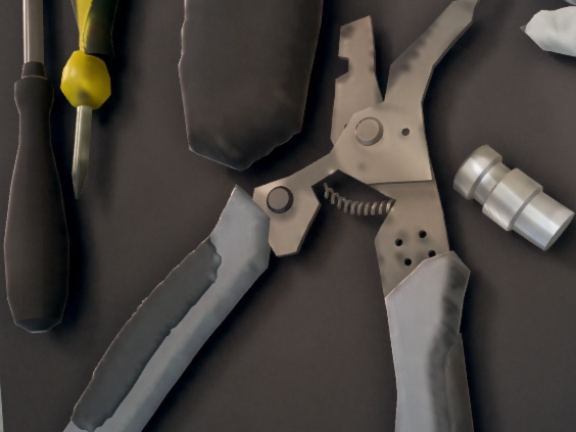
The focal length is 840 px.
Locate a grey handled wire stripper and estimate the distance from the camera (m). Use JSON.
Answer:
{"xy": [218, 275], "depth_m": 0.268}

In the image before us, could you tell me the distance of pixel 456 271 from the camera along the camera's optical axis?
24.2 centimetres

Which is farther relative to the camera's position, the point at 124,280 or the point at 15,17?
the point at 15,17

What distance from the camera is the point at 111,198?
304 millimetres

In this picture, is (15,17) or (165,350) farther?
(15,17)

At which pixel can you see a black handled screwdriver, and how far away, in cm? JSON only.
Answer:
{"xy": [31, 310], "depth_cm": 28.1}

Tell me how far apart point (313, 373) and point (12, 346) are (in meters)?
0.11

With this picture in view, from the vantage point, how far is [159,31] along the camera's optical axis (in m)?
0.31

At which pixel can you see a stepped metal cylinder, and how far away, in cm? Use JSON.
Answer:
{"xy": [518, 209], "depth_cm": 23.7}

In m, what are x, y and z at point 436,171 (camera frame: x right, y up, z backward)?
(0.047, 0.014, -0.265)

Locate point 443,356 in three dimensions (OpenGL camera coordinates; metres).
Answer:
(0.045, -0.040, -0.238)

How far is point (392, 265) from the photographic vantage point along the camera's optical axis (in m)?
0.26

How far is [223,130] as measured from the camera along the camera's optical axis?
0.867 ft

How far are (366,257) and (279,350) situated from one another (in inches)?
1.62

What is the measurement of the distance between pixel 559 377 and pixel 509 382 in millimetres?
14

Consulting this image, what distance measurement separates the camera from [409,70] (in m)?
0.27

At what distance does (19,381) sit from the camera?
0.30 metres

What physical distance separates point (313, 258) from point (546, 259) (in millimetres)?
74

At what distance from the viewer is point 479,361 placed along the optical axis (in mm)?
248

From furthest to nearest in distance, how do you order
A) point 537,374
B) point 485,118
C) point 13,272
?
point 13,272 > point 485,118 > point 537,374
